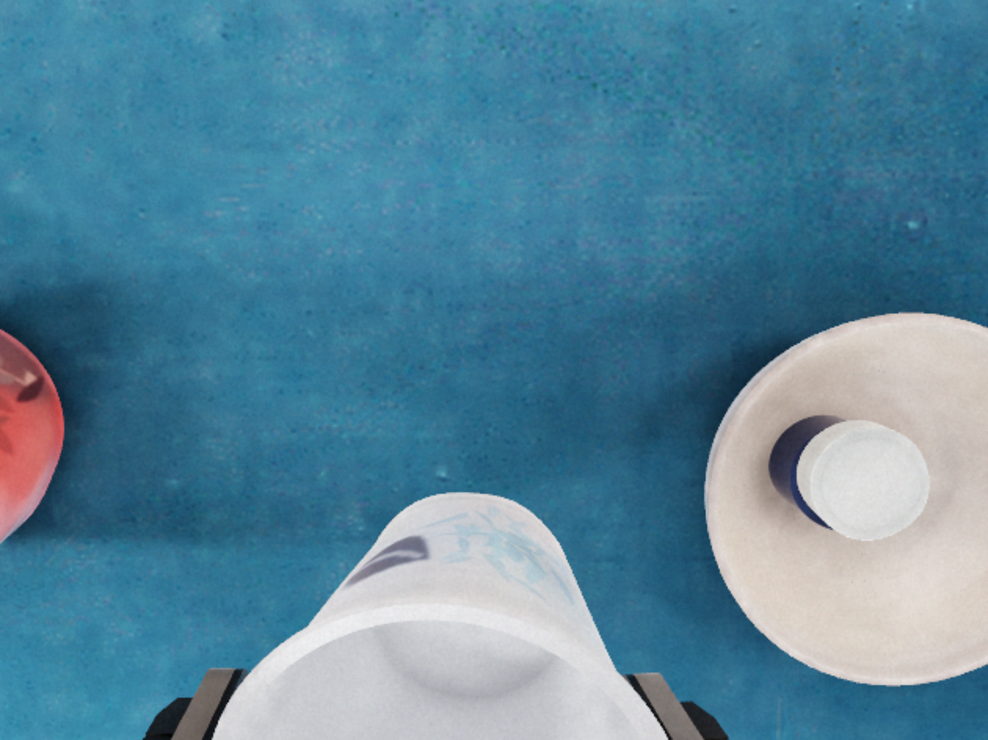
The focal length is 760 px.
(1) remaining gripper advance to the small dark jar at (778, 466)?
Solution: 124 mm.
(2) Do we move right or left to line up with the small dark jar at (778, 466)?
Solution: Right.
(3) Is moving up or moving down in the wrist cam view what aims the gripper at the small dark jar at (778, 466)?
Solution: Up.
